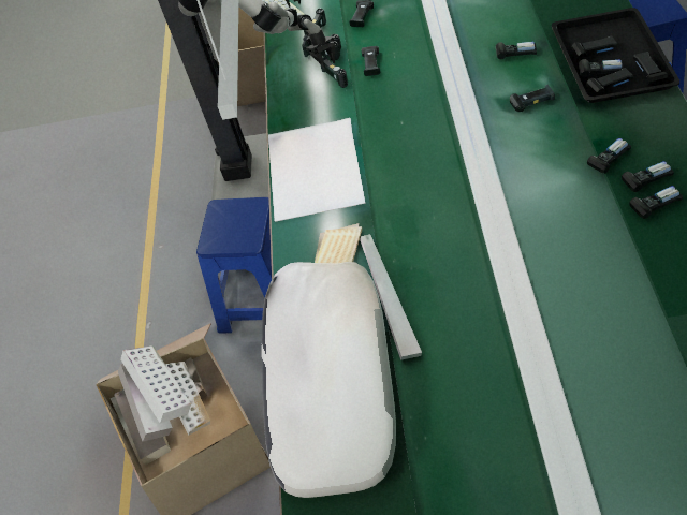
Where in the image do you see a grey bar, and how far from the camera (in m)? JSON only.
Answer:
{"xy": [402, 327], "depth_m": 2.214}

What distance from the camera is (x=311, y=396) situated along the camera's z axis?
2.00m

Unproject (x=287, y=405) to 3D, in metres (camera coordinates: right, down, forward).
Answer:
(-0.153, 0.400, 2.004)

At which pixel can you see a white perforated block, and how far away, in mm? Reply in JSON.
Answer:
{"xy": [139, 362], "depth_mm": 2617}

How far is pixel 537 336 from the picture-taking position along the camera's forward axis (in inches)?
84.68

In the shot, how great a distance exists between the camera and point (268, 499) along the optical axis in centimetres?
271.3

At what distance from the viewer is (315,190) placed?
2622 mm

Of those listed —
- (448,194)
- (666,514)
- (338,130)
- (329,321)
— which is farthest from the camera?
(338,130)

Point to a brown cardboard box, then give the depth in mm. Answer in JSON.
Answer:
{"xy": [227, 471], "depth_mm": 2647}

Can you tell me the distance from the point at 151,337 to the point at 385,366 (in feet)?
4.95

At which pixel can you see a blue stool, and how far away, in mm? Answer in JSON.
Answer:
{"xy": [243, 234], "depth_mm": 2881}

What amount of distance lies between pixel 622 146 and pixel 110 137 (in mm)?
2771

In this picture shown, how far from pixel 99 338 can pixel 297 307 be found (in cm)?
145.2

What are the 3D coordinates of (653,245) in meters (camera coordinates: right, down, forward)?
(0.950, -0.038, 2.270)

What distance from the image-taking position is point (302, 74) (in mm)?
3036

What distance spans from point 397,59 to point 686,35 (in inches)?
53.78

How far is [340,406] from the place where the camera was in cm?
197.6

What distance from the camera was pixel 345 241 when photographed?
7.993ft

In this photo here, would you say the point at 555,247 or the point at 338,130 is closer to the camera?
the point at 555,247

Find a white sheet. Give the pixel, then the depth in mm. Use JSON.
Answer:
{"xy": [326, 150], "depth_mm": 2735}

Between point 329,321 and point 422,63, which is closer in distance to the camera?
point 329,321

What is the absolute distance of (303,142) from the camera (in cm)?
278.3
